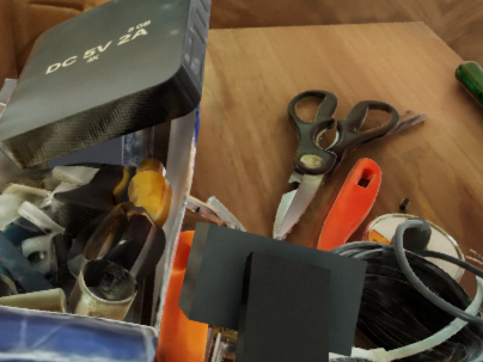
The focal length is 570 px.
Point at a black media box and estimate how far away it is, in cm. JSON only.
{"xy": [42, 120], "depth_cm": 29.3}
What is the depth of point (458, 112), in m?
0.48
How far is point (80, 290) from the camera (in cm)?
22.1
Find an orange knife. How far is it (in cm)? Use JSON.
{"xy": [338, 225], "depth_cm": 35.3}
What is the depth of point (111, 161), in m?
0.36
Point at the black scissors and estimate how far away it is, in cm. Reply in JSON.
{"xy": [315, 173], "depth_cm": 38.5}
